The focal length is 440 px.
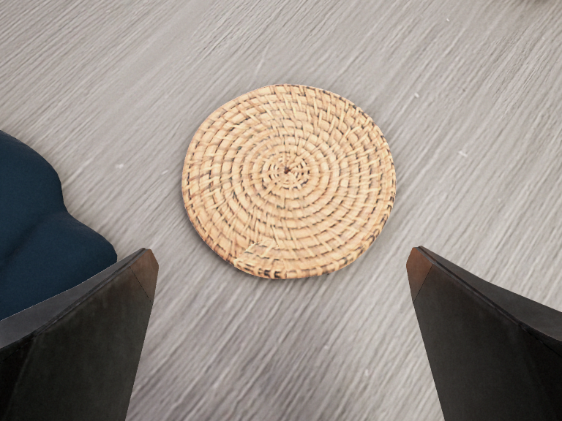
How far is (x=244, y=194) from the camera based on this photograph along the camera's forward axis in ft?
0.691

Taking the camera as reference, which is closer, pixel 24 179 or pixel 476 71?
pixel 24 179

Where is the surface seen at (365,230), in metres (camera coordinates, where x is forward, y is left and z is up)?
(0.202, -0.039, -0.009)

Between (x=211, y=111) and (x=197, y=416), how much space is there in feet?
0.489

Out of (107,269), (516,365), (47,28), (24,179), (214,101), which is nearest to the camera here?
(516,365)

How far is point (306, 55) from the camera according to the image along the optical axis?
0.249 metres

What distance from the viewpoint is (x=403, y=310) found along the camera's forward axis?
19.6cm

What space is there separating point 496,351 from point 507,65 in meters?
0.206

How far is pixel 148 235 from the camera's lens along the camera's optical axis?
0.211 meters

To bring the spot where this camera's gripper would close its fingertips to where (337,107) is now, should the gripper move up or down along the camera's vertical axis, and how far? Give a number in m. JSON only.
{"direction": "up", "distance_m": 0.064}

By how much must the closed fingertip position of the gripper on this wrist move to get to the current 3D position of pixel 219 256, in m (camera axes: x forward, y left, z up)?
(0.061, 0.027, -0.011)

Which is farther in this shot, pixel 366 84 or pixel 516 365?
pixel 366 84

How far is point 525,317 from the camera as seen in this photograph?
0.083 meters

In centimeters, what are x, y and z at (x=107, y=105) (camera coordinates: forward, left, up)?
(23.8, 9.4, 5.7)

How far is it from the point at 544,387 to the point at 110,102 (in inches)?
9.14

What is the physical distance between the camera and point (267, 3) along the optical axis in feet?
0.863

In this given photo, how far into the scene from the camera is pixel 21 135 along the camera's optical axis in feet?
0.763

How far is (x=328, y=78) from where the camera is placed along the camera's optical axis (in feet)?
0.795

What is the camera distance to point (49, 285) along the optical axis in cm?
18.2

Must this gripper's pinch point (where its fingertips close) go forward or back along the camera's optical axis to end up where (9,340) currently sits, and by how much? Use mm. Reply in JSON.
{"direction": "back", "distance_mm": 64}

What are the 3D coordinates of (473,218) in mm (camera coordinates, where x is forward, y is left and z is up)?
(211, -93, -4)

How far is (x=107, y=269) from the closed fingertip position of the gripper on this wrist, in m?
0.051

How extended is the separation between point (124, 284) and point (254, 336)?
0.284 ft

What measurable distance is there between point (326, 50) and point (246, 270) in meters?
0.135

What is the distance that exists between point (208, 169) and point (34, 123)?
102mm

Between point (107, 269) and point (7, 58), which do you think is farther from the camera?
point (7, 58)

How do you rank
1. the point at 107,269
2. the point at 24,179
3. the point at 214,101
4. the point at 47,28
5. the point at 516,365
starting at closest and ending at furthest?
the point at 516,365
the point at 107,269
the point at 24,179
the point at 214,101
the point at 47,28
